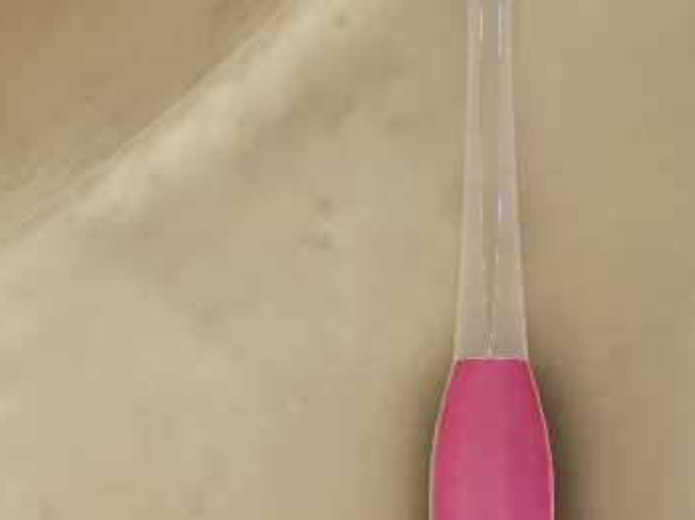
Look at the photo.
Operator: How far is the pink toothbrush at (511, 455) away from the spot at pixel (668, 151)? Tell me briefly.
Robot: Best guess: 39 millimetres.
Operator: How far apart are the spot at pixel (487, 433) and the spot at pixel (80, 511) in real space, point to point? Answer in a sentence.
Robot: That's roughly 45 millimetres.
Operator: If you stretched a string from the spot at pixel (410, 98) straight to the spot at pixel (94, 288), how long would it be? Tell me briefly.
Robot: Straight line: 40 millimetres.
Operator: Could you estimate how far the spot at pixel (80, 511) is from the camera? Tell me briefly.
Robot: Approximately 181 millimetres.
